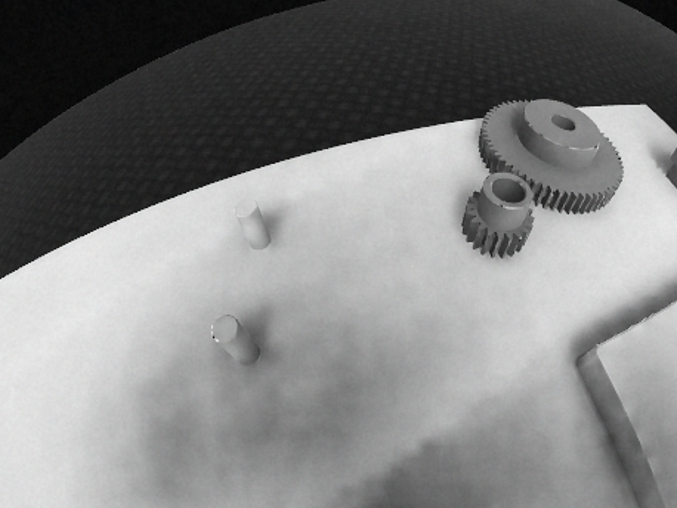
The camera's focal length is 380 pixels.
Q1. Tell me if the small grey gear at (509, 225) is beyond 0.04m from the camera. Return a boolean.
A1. true

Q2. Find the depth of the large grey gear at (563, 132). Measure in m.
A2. approx. 0.117m

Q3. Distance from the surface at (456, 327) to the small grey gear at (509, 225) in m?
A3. approx. 0.034m

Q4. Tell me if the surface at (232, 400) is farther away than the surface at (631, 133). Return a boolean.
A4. false

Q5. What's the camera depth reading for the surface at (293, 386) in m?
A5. approx. 0.097m

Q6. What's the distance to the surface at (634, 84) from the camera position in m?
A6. approx. 0.189m

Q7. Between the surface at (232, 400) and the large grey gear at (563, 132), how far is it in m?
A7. approx. 0.143m

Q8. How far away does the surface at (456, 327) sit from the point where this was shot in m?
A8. approx. 0.101m

